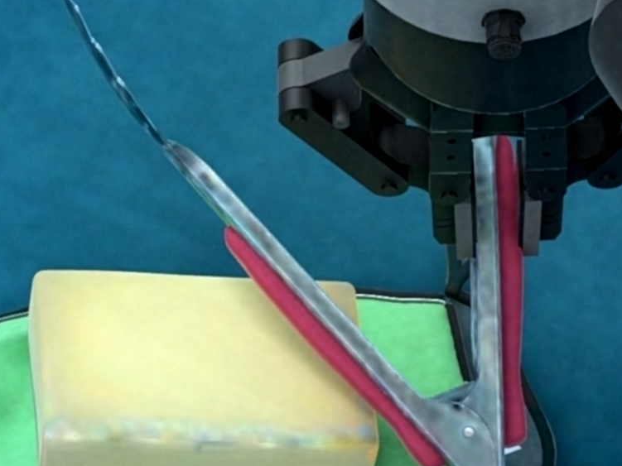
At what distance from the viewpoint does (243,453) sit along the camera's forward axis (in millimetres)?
1109

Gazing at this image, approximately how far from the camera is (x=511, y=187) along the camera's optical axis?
1123 mm

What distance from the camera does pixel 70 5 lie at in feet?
3.72

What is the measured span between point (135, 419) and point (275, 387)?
4.6cm

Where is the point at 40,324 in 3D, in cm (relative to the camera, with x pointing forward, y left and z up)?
(112.8, 8.4, -2.8)

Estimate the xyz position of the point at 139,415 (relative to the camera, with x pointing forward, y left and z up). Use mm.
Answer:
(1107, 52, -55)

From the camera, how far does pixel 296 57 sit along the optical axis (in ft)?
3.46

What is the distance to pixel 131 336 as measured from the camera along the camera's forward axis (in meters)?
1.13

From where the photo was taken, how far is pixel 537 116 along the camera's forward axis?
3.401 ft

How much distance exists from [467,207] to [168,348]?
0.10 meters

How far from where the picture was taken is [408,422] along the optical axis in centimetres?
110.8

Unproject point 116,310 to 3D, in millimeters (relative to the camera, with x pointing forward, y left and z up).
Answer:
(1134, 61, -24)

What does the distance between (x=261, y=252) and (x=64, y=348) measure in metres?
0.07

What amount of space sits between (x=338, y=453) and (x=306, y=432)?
12mm

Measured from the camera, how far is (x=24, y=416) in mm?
1190

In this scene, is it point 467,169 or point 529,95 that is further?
point 467,169

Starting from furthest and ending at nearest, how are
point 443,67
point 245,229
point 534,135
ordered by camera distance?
point 245,229, point 534,135, point 443,67

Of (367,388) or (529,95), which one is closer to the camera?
(529,95)

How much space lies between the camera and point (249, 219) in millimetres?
1120

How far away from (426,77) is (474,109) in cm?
1.7

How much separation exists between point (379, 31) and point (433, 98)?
0.95 inches

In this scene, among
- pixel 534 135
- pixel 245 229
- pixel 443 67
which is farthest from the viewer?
pixel 245 229
